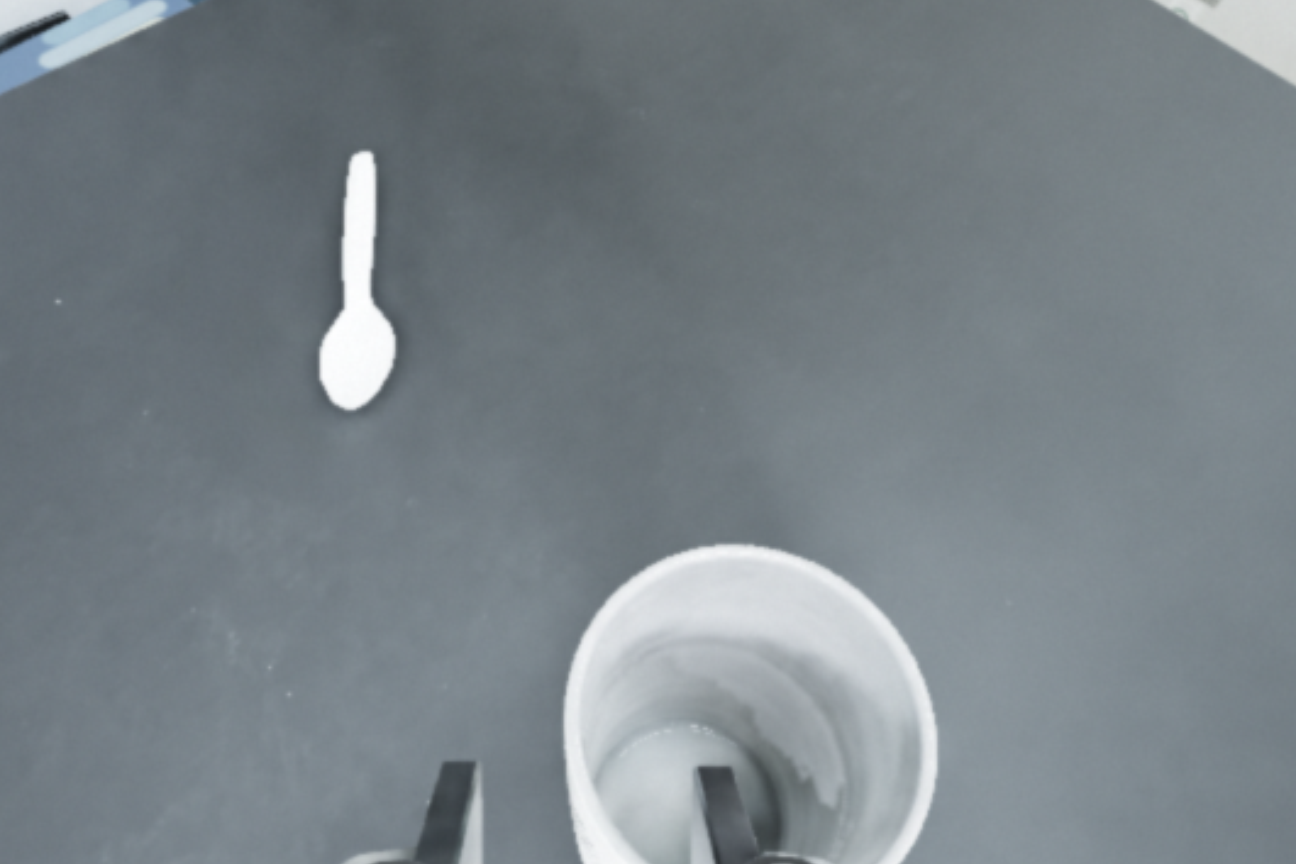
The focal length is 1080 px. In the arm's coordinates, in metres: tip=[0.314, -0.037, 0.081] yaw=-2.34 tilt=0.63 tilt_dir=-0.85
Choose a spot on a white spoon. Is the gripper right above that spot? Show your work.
White spoon: pixel (362, 333)
Spot straight below the gripper: below the image
Gap right in the image ≈ -0.084 m
Gap up in the image ≈ 0.219 m
Image right, in the arm's axes = (cos(yaw), sin(yaw)) = (cos(-2.34), sin(-2.34)) = (-0.696, -0.718)
Image up, in the arm's axes = (-sin(yaw), cos(yaw)) = (0.718, -0.696)
Move = gap right × image right + gap up × image up = -0.084 × (-0.696, -0.718) + 0.219 × (0.718, -0.696) = (0.216, -0.092) m
New position = tip + move = (0.314, -0.037) + (0.216, -0.092) = (0.530, -0.129) m
Length of the move = √(0.216² + (-0.092)²) = 0.235 m
Lined up (within 0.02 m)? 0.235 ≥ 0.02, so no
